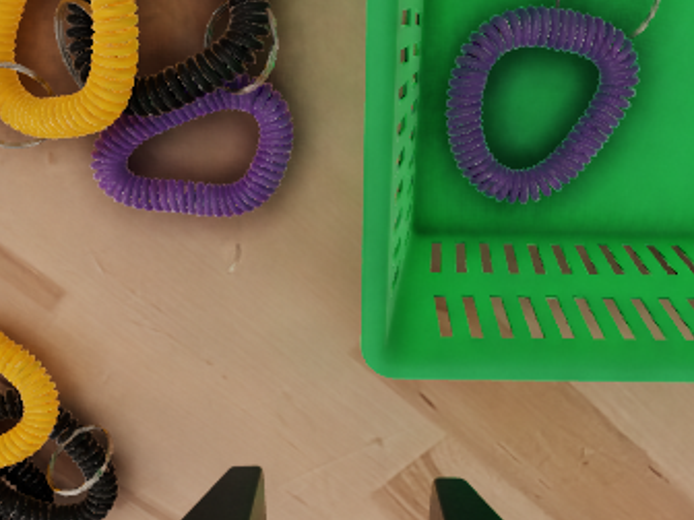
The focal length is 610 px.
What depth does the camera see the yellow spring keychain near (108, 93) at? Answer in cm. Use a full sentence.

The camera depth at the yellow spring keychain near (108, 93) is 15.0 centimetres.

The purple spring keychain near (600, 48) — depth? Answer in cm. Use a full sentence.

The purple spring keychain near (600, 48) sits 15.7 centimetres from the camera.

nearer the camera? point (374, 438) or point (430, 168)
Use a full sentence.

Between point (430, 168) and point (374, 438), the nearer to the camera turns out to be point (430, 168).

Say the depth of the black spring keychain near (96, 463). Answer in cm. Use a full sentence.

The depth of the black spring keychain near (96, 463) is 21.4 centimetres.

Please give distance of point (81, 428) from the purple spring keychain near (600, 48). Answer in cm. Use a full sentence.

The distance of point (81, 428) from the purple spring keychain near (600, 48) is about 19.9 centimetres.

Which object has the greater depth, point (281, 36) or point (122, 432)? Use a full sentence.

For point (281, 36) versus point (122, 432), the deeper object is point (122, 432).

